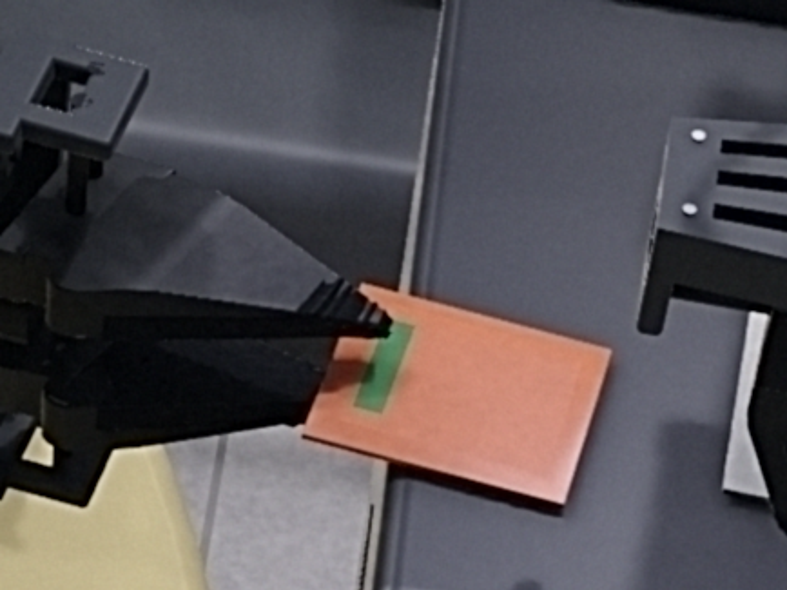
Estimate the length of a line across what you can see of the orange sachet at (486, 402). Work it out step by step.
Physical size: about 7.4 cm
Opposite edges: (331, 361), (587, 429)
Size in pixels = sqrt((587 - 331)^2 + (429 - 361)^2) = 265 px
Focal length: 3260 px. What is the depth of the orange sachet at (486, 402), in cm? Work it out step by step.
Distance from the camera = focal length * physical size / size in pixels = 3260 * 7.4 / 265 = 91.0 cm
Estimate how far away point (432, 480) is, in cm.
90.0
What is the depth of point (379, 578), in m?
0.875
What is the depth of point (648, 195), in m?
0.995
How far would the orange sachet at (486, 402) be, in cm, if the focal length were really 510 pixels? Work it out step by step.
Distance from the camera = focal length * physical size / size in pixels = 510 * 7.4 / 265 = 14.2 cm
